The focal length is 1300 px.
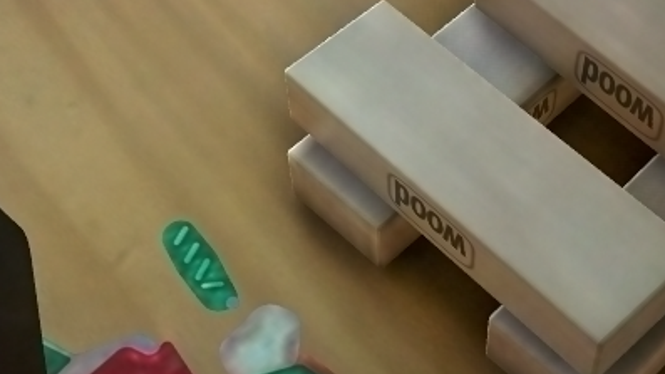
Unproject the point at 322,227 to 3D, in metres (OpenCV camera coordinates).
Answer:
(-0.002, 0.008, 0.247)

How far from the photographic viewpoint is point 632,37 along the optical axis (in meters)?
0.23

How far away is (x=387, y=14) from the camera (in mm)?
236

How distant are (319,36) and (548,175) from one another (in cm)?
7.6

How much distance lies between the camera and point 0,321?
7.0 cm

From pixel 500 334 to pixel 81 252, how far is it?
8.2 centimetres

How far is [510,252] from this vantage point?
0.679ft

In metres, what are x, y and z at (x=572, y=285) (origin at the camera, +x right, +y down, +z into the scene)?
(0.038, 0.016, 0.203)

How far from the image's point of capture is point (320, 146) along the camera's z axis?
0.24m

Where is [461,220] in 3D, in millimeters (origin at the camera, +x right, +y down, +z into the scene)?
(21, 5, 211)

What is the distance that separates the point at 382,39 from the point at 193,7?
0.202 ft

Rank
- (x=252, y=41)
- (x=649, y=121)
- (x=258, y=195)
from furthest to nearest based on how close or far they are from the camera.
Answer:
(x=252, y=41) → (x=258, y=195) → (x=649, y=121)

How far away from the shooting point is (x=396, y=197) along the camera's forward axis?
0.738 ft

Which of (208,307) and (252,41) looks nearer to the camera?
(208,307)

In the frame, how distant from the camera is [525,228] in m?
0.21

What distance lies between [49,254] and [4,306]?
7.08 inches

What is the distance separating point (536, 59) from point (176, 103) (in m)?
0.07

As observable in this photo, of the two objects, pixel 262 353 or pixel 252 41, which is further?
pixel 252 41

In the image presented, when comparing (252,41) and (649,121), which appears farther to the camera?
(252,41)

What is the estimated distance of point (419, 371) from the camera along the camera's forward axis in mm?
229

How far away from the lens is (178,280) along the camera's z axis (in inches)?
9.54

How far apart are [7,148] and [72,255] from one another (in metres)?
0.03

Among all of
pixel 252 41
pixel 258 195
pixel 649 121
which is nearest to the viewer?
pixel 649 121
